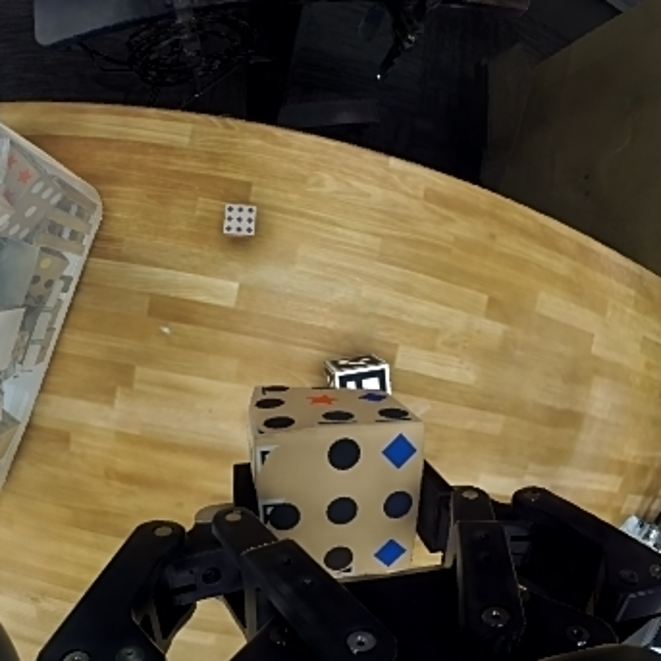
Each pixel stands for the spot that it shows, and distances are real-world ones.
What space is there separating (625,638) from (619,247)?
0.848 m

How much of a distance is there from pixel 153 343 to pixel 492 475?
44.9cm

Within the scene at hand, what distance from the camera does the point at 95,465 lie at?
0.453 metres

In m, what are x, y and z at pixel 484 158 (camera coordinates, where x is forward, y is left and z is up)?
(1.270, -0.480, 0.523)

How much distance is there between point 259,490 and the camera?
5.19 inches

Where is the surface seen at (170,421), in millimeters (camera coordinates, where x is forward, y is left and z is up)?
(465, 174, -98)

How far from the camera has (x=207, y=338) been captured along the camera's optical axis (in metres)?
0.464

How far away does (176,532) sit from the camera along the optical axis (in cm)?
9.9

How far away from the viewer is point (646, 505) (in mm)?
630

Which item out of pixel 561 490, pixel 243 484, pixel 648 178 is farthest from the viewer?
pixel 648 178

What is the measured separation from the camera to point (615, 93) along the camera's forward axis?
0.834 metres

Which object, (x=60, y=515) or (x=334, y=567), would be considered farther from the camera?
(x=60, y=515)

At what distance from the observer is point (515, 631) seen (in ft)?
0.202

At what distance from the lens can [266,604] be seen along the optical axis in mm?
86

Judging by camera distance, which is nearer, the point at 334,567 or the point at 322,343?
the point at 334,567

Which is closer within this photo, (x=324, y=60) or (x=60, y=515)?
(x=60, y=515)

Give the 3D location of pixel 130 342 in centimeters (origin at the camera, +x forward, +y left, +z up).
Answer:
(44.8, 21.2, -0.9)

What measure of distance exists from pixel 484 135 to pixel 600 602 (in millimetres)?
1420

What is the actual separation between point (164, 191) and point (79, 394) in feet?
0.794

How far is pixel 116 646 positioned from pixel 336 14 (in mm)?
1481

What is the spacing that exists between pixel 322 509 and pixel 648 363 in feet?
2.206

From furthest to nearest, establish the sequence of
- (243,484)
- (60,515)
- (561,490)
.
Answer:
1. (561,490)
2. (60,515)
3. (243,484)

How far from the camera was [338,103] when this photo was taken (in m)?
1.115
